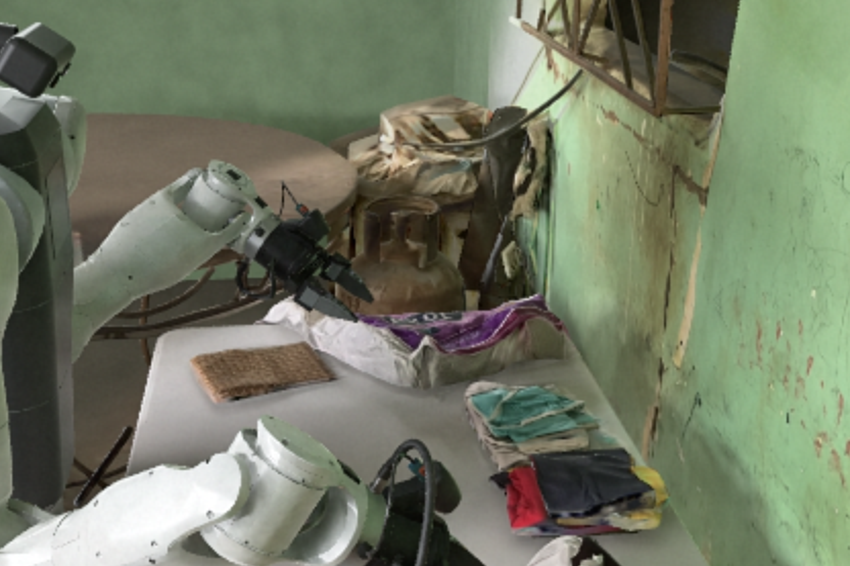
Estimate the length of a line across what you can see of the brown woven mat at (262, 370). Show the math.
Actual span: about 21.0 cm
Edge pixels: (198, 381), (324, 360)
Span in the image = sqrt((324 - 198)^2 + (381 - 360)^2) = 128 px
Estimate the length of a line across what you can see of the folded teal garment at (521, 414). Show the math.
Actual span: about 16.6 cm
Edge pixels: (478, 417), (586, 411)
Span in the image = sqrt((586 - 478)^2 + (417 - 411)^2) = 108 px
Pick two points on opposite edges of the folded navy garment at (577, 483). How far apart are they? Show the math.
Actual span: about 13.9 cm
Edge pixels: (539, 487), (641, 478)
Span in the image = sqrt((641 - 539)^2 + (487 - 478)^2) = 102 px
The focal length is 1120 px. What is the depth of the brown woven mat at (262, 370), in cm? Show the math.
Depth = focal length * actual span / span in the image = 1120 * 21.0 / 128 = 183.8 cm
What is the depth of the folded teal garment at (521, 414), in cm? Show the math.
Depth = focal length * actual span / span in the image = 1120 * 16.6 / 108 = 172.1 cm
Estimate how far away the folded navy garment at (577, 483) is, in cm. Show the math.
Depth = focal length * actual span / span in the image = 1120 * 13.9 / 102 = 152.6 cm
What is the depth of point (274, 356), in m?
1.894
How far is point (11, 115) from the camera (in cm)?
103.8
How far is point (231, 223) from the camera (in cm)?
157.9
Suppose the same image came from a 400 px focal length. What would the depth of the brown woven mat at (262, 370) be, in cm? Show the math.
Depth = focal length * actual span / span in the image = 400 * 21.0 / 128 = 65.6 cm
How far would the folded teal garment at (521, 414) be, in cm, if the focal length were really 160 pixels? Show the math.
Depth = focal length * actual span / span in the image = 160 * 16.6 / 108 = 24.6 cm
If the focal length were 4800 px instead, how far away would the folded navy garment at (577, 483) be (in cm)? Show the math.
Depth = focal length * actual span / span in the image = 4800 * 13.9 / 102 = 654.1 cm
